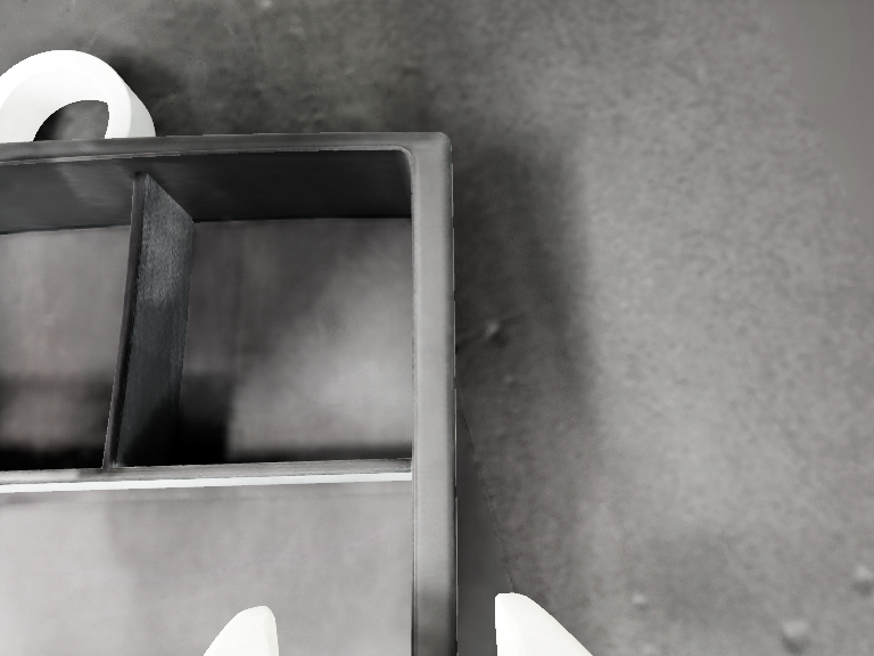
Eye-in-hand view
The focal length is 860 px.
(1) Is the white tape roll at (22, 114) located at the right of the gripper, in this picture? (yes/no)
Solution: No
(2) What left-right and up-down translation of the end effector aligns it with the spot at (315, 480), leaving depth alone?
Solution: Left: 2.8 cm, then up: 0.7 cm
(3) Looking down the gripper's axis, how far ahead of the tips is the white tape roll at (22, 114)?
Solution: Roughly 11.3 cm
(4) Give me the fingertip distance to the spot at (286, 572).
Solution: Roughly 7.1 cm
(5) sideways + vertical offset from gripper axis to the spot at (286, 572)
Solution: Left: 3.7 cm, then down: 2.1 cm
